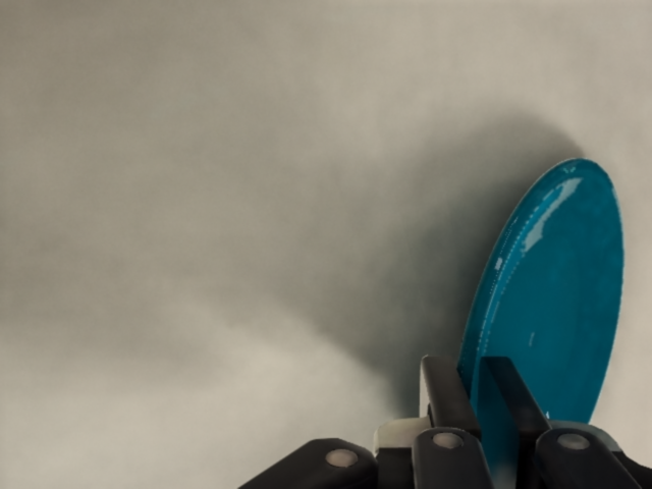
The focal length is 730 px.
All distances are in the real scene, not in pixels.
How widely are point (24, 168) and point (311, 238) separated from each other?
0.061m

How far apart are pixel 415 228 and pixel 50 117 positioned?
0.291ft

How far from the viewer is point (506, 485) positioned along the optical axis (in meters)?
0.139

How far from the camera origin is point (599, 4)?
197 mm

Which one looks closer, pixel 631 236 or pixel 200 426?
pixel 200 426

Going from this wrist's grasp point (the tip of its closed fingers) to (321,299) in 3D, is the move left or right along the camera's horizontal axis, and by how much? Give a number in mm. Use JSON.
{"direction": "left", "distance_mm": 33}

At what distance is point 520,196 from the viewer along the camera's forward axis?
19.7 cm

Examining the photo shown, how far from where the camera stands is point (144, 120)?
134mm

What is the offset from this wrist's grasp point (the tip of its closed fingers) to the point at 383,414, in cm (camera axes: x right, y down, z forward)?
(-1.7, 0.9, 1.8)

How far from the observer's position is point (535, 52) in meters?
0.187

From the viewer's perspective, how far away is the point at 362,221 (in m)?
0.168

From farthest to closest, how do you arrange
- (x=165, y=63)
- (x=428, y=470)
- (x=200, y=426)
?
(x=200, y=426)
(x=165, y=63)
(x=428, y=470)

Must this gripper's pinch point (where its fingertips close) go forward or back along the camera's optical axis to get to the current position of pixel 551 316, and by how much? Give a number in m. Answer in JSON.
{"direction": "forward", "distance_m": 0.036}

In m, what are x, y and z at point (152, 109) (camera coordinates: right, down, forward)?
(-0.032, -0.025, 0.134)

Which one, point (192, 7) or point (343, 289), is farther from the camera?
point (343, 289)

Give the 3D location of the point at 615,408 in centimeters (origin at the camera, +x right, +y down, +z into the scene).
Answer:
(9.8, 5.6, 24.9)

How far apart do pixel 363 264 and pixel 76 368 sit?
67 mm

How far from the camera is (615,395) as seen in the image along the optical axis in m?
0.247

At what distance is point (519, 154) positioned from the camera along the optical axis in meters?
0.193

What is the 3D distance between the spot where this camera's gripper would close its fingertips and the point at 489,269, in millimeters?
31

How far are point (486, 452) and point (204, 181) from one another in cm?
8.3

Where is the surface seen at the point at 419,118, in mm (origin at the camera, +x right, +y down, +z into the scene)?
(22, -29, 170)

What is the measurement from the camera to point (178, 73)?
0.135 m

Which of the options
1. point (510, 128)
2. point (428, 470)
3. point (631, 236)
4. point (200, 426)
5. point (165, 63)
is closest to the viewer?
point (428, 470)

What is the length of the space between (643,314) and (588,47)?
0.097m

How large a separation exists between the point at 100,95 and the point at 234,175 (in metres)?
0.031

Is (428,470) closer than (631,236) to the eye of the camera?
Yes
